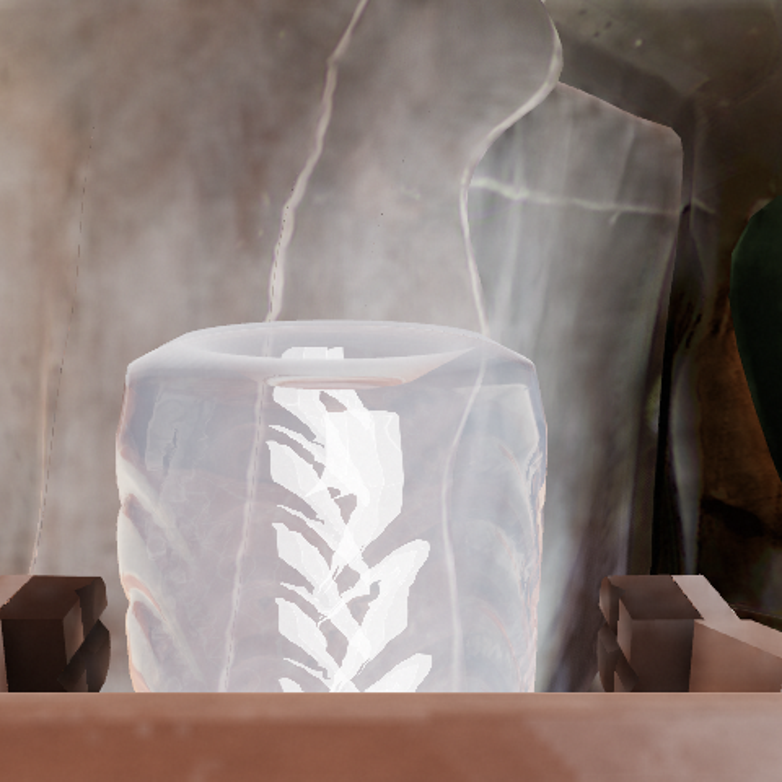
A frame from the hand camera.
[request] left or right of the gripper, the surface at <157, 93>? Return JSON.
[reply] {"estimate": "left"}
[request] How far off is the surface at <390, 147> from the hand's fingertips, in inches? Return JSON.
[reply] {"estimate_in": 12.0}
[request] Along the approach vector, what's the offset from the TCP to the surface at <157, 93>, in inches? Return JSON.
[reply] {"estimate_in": 9.2}
